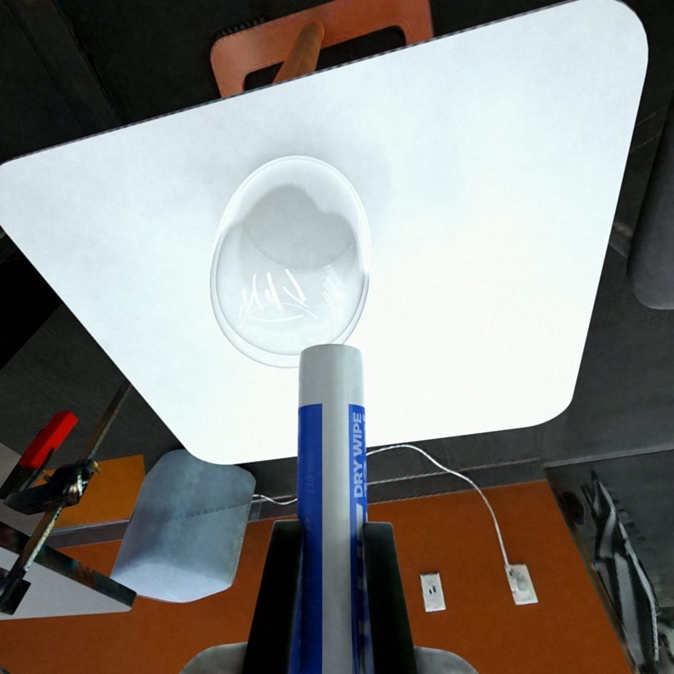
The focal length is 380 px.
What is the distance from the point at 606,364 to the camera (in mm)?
1244

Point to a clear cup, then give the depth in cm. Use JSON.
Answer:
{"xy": [287, 269], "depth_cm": 15.3}

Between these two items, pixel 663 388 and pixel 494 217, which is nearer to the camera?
pixel 494 217

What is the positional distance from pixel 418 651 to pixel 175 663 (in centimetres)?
198.9

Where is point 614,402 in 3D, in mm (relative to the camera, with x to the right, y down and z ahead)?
(1006, 236, 1374)

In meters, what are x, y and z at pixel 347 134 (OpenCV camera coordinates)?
(0.006, -0.117, 0.220)

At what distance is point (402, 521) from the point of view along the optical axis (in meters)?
1.62

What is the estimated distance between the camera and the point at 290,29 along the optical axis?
66.8 cm

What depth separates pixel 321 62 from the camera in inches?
27.89

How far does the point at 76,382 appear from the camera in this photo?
1.30 m

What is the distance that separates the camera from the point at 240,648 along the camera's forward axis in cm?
6.6

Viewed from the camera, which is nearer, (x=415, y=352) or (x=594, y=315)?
(x=415, y=352)

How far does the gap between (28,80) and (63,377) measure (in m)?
0.90

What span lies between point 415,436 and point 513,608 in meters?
1.31

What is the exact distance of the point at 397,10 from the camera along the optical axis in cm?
65.1

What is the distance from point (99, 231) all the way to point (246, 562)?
1809 mm

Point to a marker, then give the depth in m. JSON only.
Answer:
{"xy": [321, 471], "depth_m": 0.090}

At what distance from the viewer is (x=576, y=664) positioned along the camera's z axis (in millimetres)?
1160
